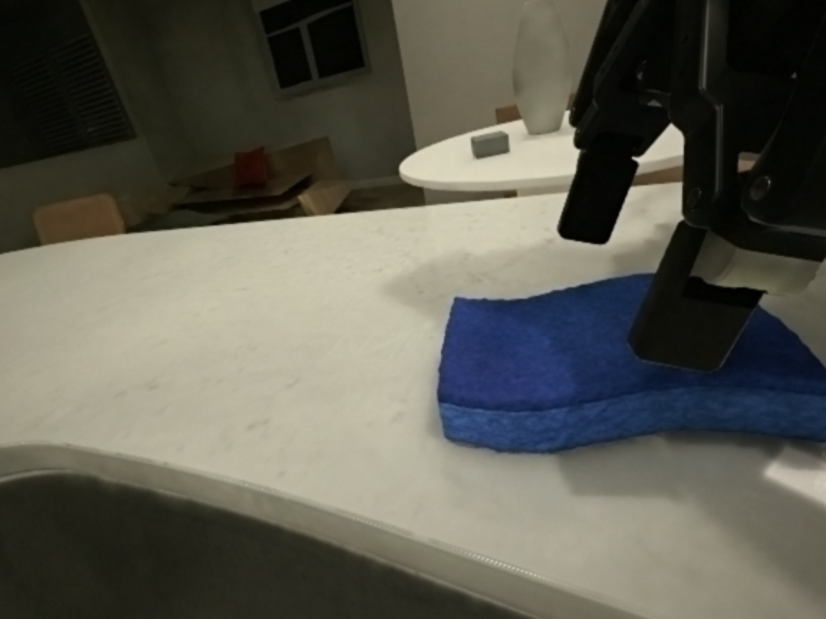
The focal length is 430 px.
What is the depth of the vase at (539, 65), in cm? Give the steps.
Real size ≈ 19.8 cm
Edge pixels: (511, 65), (571, 65)
Apparent size = 571 - 511 = 60 px
Depth = focal length · real size / apparent size = 430 · 19.8 / 60 = 141.9 cm
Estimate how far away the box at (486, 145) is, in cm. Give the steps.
Real size ≈ 11.9 cm
Edge pixels: (471, 148), (508, 141)
Apparent size = √((508 - 471)² + (148 - 141)²) = 38 px
Depth = focal length · real size / apparent size = 430 · 11.9 / 38 = 134.7 cm
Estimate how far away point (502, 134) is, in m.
1.416
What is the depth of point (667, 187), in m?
0.344
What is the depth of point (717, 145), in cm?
8.9
